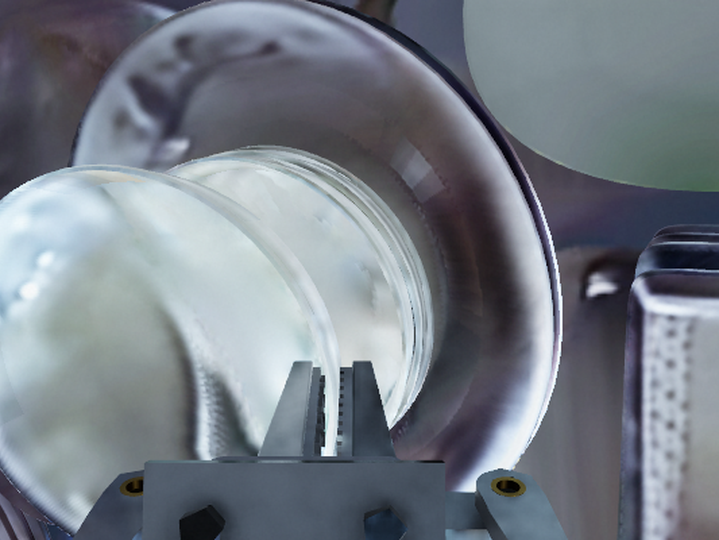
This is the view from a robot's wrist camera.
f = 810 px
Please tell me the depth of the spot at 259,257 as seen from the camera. 20.7 cm
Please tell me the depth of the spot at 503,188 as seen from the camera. 22.9 cm
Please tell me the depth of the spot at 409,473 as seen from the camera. 7.2 cm
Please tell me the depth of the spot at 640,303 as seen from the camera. 24.1 cm
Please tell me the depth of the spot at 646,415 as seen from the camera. 24.9 cm
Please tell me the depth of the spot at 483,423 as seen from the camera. 26.0 cm
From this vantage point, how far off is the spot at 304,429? 16.6 cm
